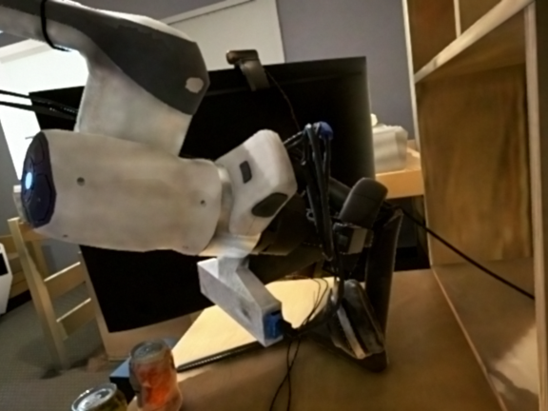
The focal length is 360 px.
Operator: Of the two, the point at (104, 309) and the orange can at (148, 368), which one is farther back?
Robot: the point at (104, 309)
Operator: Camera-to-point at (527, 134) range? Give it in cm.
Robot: roughly 80.5 cm
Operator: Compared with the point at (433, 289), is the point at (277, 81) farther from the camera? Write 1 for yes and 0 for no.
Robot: 0
